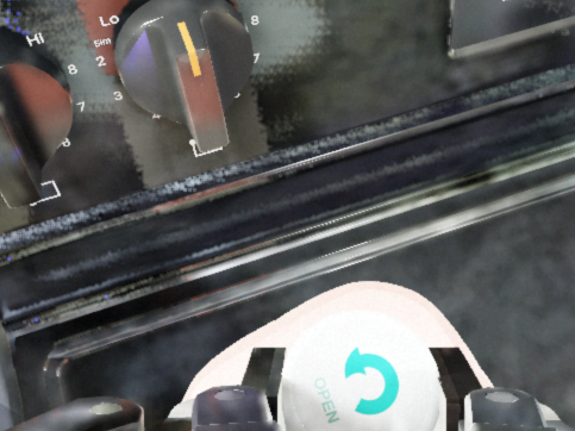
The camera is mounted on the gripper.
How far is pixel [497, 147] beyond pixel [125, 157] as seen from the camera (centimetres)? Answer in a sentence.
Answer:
Pixel [497, 147] is 15.0 cm farther back.
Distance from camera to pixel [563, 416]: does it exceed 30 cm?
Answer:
yep
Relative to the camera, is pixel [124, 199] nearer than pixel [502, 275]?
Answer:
yep
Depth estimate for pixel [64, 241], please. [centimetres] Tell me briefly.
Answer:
Looks like 41.3 cm.
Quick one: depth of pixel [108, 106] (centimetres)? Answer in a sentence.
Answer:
I'd estimate 31.5 cm.
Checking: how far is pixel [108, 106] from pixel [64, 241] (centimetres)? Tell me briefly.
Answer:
About 12.2 cm apart.
